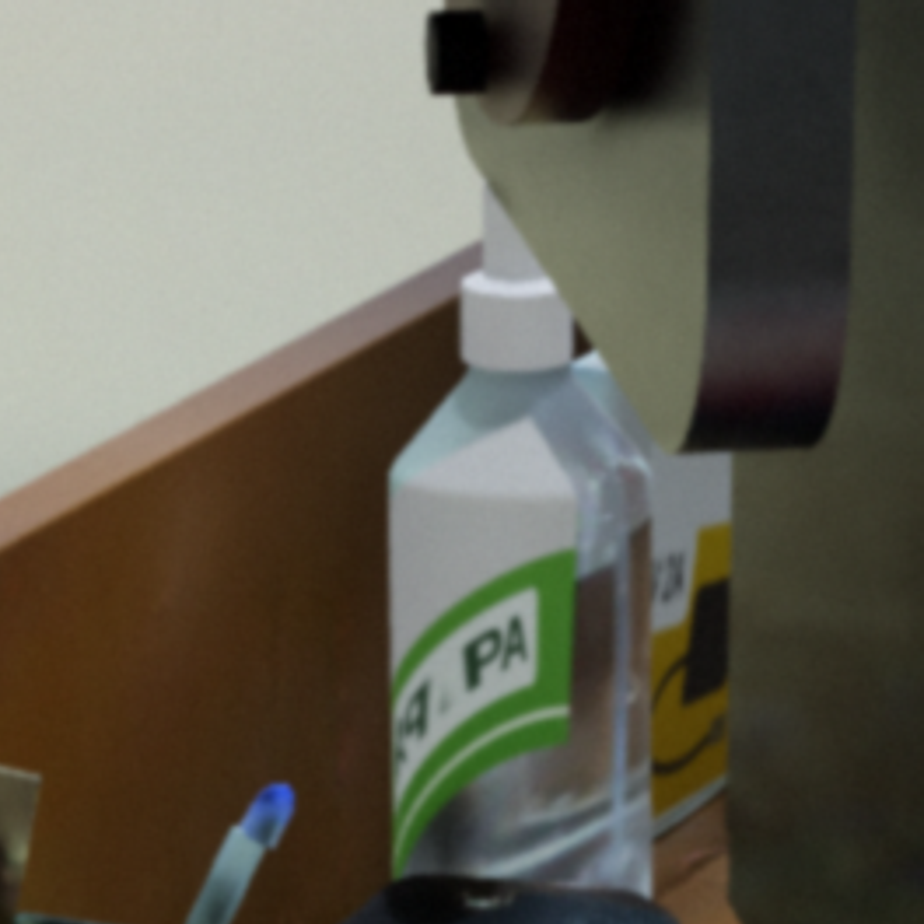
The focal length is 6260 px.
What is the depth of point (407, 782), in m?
1.489
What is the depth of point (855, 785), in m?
0.774
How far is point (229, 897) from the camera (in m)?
1.264
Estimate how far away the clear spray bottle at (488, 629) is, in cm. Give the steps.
Actual span ~ 6.1 cm
Endpoints: (392, 629), (650, 629)
Span in the image = 650 - 392 = 258 px
Depth = focal length * actual span / span in the image = 6260 * 6.1 / 258 = 148.0 cm
